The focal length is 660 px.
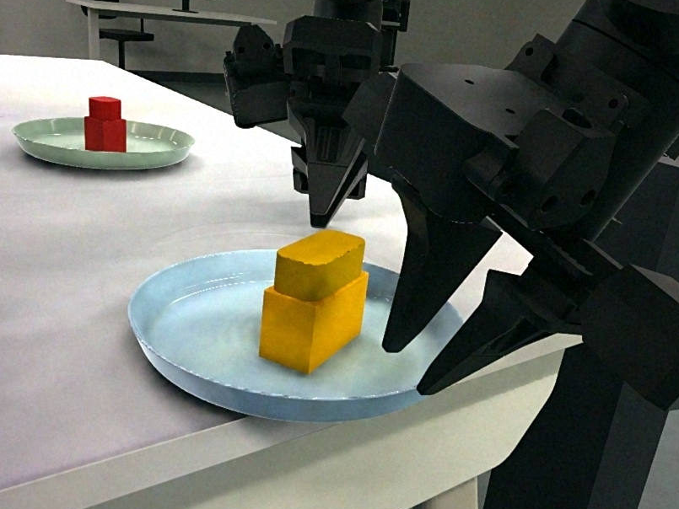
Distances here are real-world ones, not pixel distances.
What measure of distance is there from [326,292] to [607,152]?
0.583ft

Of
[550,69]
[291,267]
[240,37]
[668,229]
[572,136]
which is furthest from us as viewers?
[668,229]

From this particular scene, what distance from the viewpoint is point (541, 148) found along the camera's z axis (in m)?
0.181

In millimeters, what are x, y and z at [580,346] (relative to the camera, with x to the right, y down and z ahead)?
(272, 104, 733)

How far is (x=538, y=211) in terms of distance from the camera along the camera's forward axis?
0.183m

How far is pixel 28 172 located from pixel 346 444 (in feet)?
1.402

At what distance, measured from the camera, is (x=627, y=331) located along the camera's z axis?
20.0 centimetres

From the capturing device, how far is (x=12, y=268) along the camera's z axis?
435mm

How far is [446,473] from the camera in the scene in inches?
19.10

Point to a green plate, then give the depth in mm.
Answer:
[36,134], 745 mm

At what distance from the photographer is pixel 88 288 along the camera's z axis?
0.419 metres

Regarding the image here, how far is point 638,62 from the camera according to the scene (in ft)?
0.704

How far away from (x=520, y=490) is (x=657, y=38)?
2.512 feet

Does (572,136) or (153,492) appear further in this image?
(153,492)

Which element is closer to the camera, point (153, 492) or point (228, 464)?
point (153, 492)

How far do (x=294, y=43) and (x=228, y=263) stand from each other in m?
0.146

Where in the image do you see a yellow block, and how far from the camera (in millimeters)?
(332, 286), 337 millimeters

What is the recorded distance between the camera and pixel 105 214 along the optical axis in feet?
1.815

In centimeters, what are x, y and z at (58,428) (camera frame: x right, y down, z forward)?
(-12.0, 7.4, 28.8)
